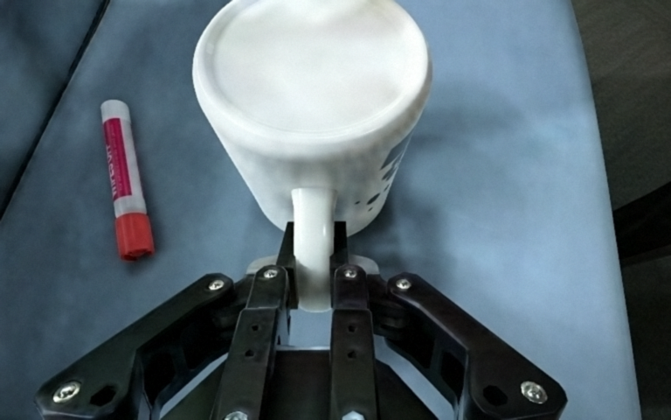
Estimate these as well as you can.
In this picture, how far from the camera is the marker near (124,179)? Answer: About 21.9 cm.
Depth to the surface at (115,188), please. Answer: About 21.7 cm.
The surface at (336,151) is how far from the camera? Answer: About 12.1 cm.
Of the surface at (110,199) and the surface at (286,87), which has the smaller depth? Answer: The surface at (286,87).
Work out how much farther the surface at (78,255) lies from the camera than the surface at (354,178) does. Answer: About 7.6 cm.
